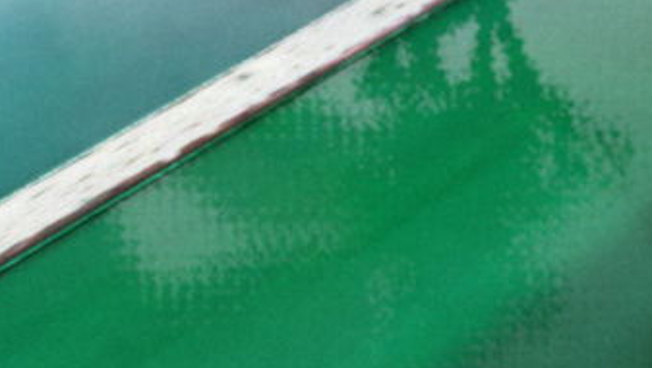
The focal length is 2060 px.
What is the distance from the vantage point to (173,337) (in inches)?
33.36

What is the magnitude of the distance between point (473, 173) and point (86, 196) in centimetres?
17.9

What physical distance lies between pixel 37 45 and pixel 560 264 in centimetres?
36.2

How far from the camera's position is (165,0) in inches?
45.11

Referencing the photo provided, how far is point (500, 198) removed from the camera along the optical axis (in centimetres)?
92.7

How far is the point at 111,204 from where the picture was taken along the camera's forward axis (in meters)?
0.952

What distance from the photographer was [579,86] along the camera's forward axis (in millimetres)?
1018

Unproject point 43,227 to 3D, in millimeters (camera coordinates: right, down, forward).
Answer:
(-128, 20, 929)

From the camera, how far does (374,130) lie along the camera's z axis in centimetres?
99.5

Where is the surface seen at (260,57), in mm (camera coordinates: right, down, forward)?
(-34, -66, 1068)

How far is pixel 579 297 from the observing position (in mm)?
850

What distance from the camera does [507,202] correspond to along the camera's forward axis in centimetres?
92.4

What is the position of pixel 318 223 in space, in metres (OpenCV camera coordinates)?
(-0.003, 0.018, 0.921)

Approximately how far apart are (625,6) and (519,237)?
242 mm

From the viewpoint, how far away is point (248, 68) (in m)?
1.057
